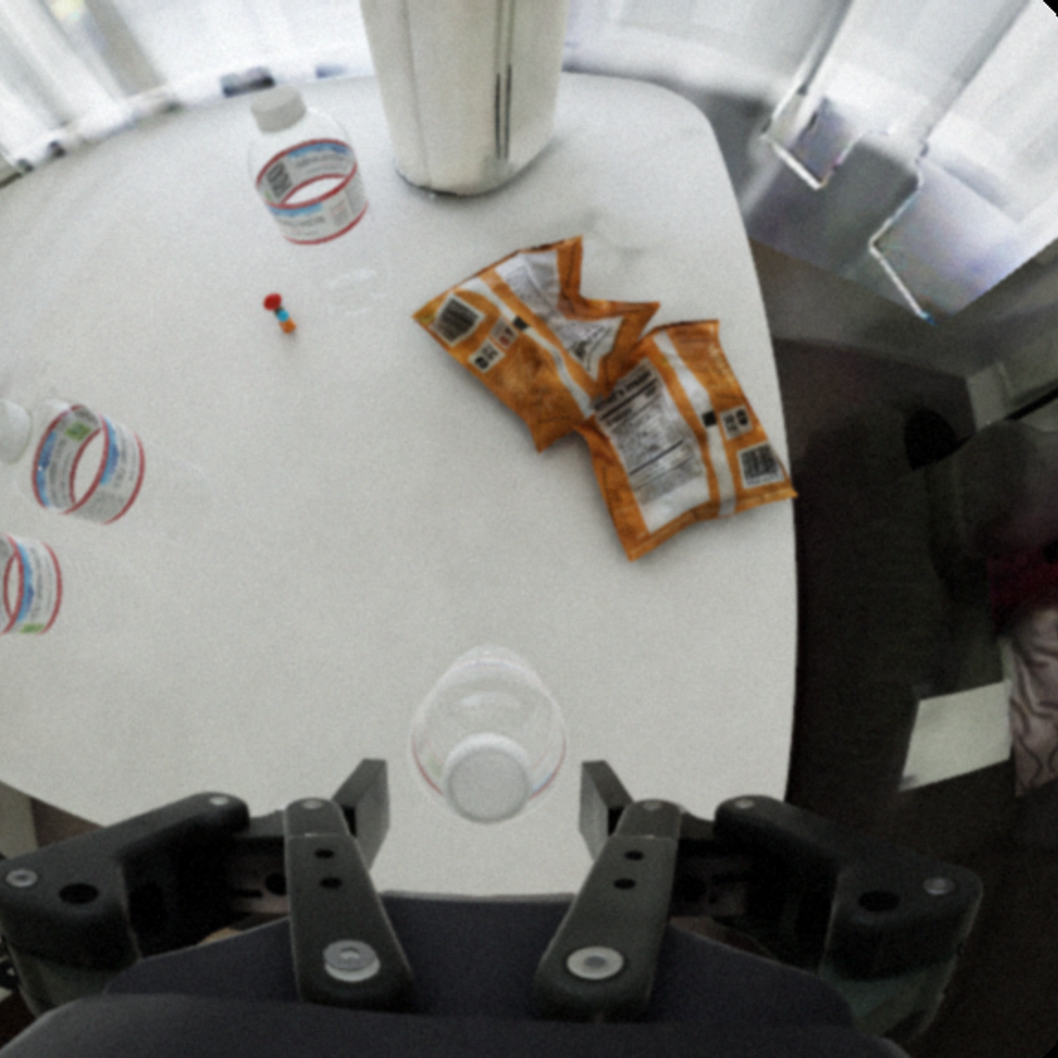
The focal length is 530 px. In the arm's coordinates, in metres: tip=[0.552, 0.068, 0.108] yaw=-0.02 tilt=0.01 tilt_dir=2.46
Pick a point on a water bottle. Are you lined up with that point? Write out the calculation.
Water bottle: pixel (326, 186)
Spot straight below the gripper: (485, 786)
Error right in the image ≈ -0.092 m
Error up in the image ≈ 0.280 m
Image right, in the arm's axes = (cos(yaw), sin(yaw)) = (cos(-0.02), sin(-0.02)) = (1.000, -0.020)
Image up, in the arm's axes = (-sin(yaw), cos(yaw)) = (0.020, 1.000)
Move = error right × image right + error up × image up = -0.092 × (1.000, -0.020) + 0.280 × (0.020, 1.000) = (-0.086, 0.282) m
Target = tip + move = (0.552, 0.068) + (-0.086, 0.282) = (0.466, 0.350) m
Length of the move = √((-0.086)² + 0.282²) = 0.295 m
Lined up (within 0.02 m)? 0.295 ≥ 0.02, so no
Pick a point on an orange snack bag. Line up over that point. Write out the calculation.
Orange snack bag: pixel (517, 307)
Spot straight below the gripper: (485, 786)
Error right in the image ≈ 0.016 m
Error up in the image ≈ 0.238 m
Image right, in the arm's axes = (cos(yaw), sin(yaw)) = (cos(-0.02), sin(-0.02)) = (1.000, -0.020)
Image up, in the arm's axes = (-sin(yaw), cos(yaw)) = (0.020, 1.000)
Move = error right × image right + error up × image up = 0.016 × (1.000, -0.020) + 0.238 × (0.020, 1.000) = (0.021, 0.238) m
Target = tip + move = (0.552, 0.068) + (0.021, 0.238) = (0.573, 0.306) m
Length of the move = √(0.021² + 0.238²) = 0.239 m
Already lined up (within 0.02 m)? 0.239 ≥ 0.02, so no
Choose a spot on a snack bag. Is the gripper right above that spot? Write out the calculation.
Snack bag: pixel (660, 471)
Spot straight below the gripper: (485, 786)
Error right in the image ≈ 0.111 m
Error up in the image ≈ 0.142 m
Image right, in the arm's axes = (cos(yaw), sin(yaw)) = (cos(-0.02), sin(-0.02)) = (1.000, -0.020)
Image up, in the arm's axes = (-sin(yaw), cos(yaw)) = (0.020, 1.000)
Move = error right × image right + error up × image up = 0.111 × (1.000, -0.020) + 0.142 × (0.020, 1.000) = (0.114, 0.140) m
Target = tip + move = (0.552, 0.068) + (0.114, 0.140) = (0.666, 0.208) m
Length of the move = √(0.114² + 0.140²) = 0.181 m
Lined up (within 0.02 m)? 0.181 ≥ 0.02, so no
